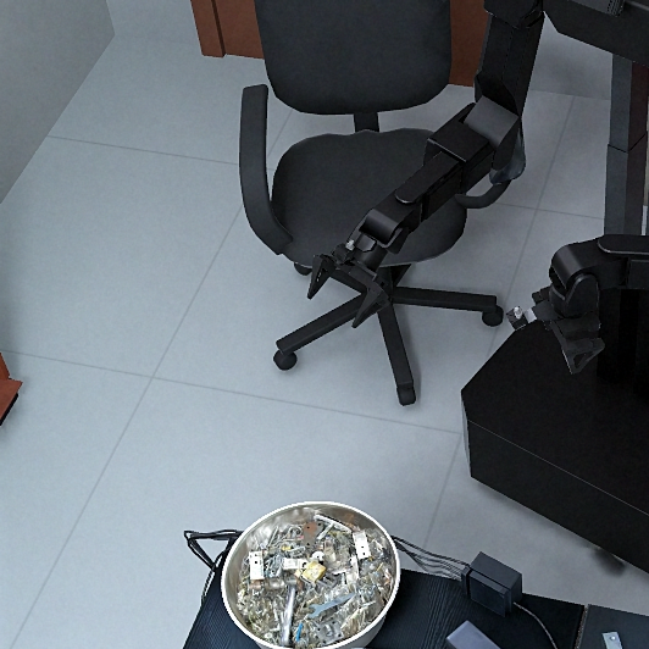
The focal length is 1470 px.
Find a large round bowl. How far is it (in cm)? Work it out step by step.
Position in the image: (233, 588)
Opposite edges: (253, 640), (374, 519)
Size in pixels = √((374 - 253)² + (640 - 519)²) = 171 px
Actual size ≈ 27.8 cm
Depth = focal length · actual size / size in pixels = 1470 · 27.8 / 171 = 239.0 cm
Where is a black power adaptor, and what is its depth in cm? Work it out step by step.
Position in the image: (487, 572)
Opposite edges: (464, 568), (520, 599)
Size in pixels = √((520 - 464)² + (599 - 568)²) = 64 px
Actual size ≈ 10.7 cm
Depth = focal length · actual size / size in pixels = 1470 · 10.7 / 64 = 245.8 cm
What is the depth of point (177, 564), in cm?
330.8
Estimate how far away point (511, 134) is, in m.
2.752
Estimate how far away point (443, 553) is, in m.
3.298
